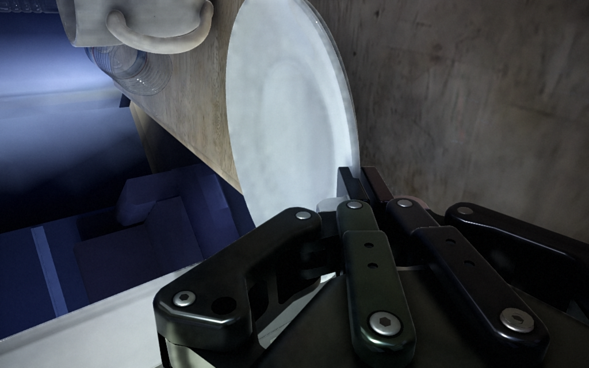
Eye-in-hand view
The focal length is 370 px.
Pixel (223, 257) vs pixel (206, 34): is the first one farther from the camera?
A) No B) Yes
A
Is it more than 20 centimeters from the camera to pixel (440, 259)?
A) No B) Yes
A
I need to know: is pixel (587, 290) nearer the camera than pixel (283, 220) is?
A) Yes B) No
A
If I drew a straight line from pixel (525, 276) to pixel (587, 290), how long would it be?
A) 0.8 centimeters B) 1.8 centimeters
B
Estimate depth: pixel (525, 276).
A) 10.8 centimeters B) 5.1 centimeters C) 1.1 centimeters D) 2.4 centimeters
A
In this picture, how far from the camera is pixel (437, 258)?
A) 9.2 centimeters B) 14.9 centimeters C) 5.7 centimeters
A
